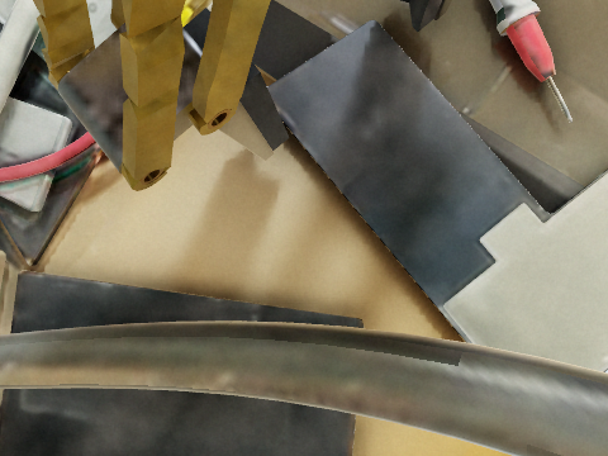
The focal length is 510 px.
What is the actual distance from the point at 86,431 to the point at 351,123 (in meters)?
0.155

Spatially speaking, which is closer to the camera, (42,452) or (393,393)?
(393,393)

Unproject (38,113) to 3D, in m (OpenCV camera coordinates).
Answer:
(-0.101, -0.044, 0.190)

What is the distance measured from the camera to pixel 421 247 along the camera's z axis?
0.613 feet

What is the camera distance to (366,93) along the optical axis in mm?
191

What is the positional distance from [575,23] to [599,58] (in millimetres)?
15

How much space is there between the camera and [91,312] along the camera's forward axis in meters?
0.195

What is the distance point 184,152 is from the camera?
204 mm

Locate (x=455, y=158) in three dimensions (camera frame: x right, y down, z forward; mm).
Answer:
(54, -25, 188)

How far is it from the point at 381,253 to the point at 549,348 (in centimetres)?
6.5

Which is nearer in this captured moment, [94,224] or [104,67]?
[104,67]

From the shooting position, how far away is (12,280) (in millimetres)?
207

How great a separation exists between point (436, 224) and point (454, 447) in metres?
0.082

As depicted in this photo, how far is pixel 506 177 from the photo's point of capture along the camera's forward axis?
0.610 feet

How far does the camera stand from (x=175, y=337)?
0.369 feet

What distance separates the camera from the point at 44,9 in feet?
0.281
